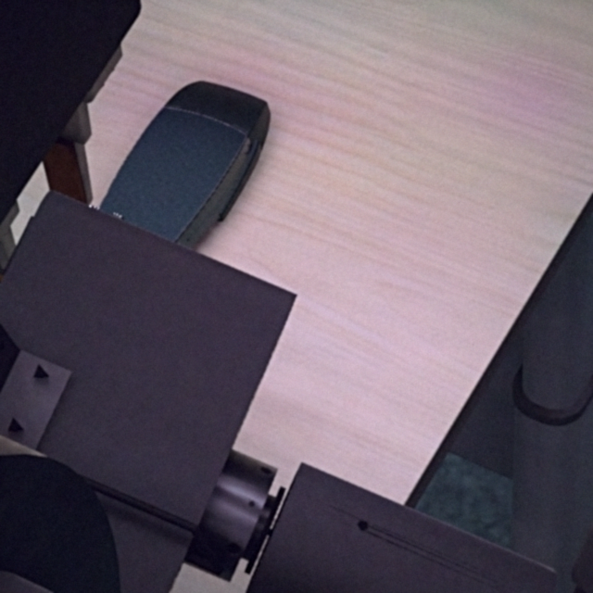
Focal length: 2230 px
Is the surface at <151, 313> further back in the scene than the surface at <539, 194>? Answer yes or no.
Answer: No
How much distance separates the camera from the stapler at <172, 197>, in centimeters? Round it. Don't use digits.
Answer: Ninety-four centimetres
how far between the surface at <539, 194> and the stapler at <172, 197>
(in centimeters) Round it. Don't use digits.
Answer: Sixteen centimetres
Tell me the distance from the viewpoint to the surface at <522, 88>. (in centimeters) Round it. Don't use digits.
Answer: Ninety-eight centimetres
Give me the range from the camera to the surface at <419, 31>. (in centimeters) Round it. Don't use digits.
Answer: One hundred centimetres
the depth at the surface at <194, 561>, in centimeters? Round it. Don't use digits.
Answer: Sixty-six centimetres
